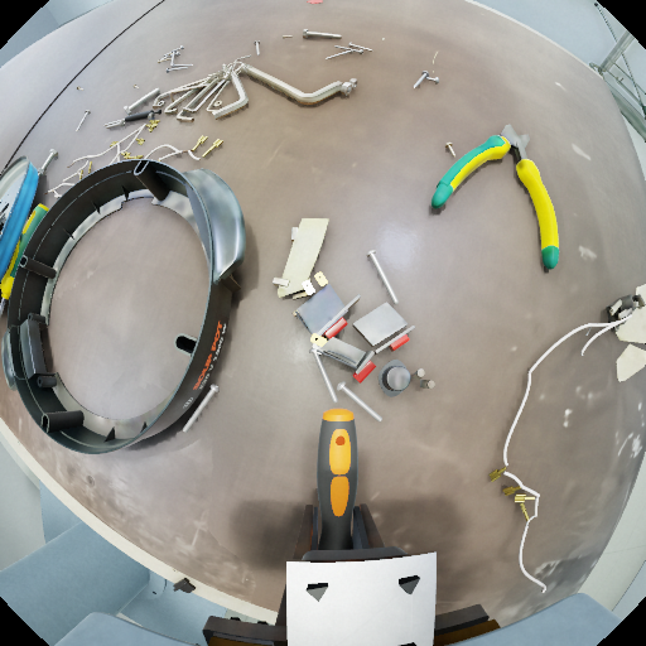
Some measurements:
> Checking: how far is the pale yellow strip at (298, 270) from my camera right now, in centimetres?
19.2 cm
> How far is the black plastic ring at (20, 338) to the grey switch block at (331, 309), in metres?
0.277 m
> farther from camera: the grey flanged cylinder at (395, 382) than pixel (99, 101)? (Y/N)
N
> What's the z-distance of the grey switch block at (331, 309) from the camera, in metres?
0.173 m
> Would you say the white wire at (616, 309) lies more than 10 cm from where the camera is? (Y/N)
Y
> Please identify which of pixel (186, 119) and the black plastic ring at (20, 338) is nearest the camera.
The black plastic ring at (20, 338)
